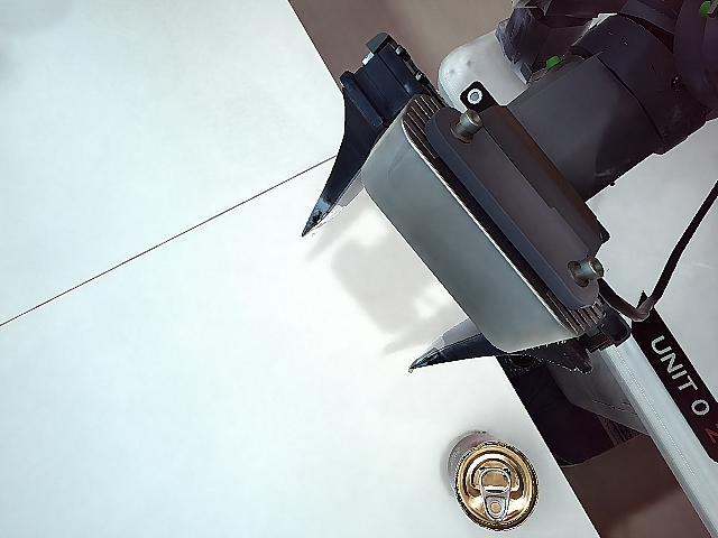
Prompt: Depth estimate for the spot at (414, 152), please. Round it.
Response: 0.10 m

Prompt: I want to know how far the spot at (439, 262) is from the camera. Round it.
Response: 0.11 m

Prompt: The spot at (622, 114) is how far from the camera? Round it.
Response: 0.15 m

Prompt: Estimate, in the real 3D scene, the distance from the spot at (599, 172) to the spot at (622, 114). Round it.
Response: 0.02 m

